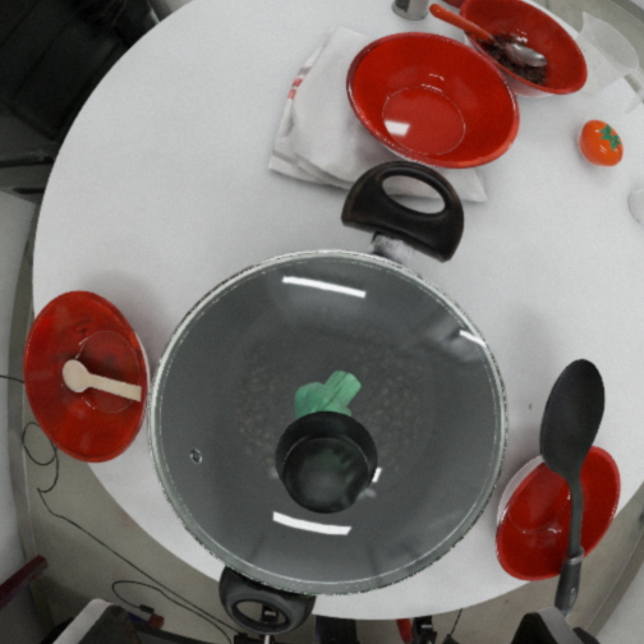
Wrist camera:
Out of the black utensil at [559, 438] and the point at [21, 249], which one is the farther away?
The point at [21, 249]

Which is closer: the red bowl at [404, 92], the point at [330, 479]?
The point at [330, 479]

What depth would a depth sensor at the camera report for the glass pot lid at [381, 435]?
0.195 metres

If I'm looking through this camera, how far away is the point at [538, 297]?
0.323 metres

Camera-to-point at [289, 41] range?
0.333 metres

